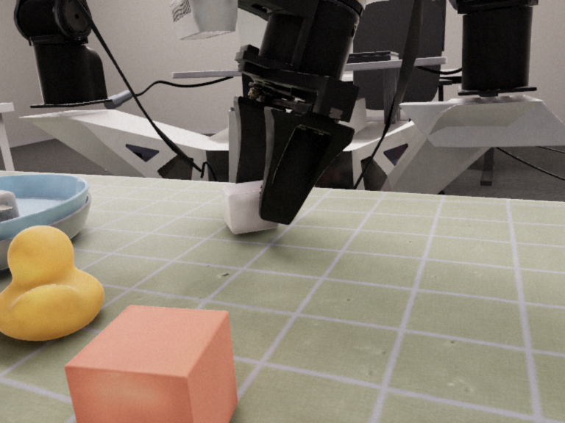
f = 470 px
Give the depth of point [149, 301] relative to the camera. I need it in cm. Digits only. 23.7
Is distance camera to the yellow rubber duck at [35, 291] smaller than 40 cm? yep
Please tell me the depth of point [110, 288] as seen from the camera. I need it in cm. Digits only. 25.5
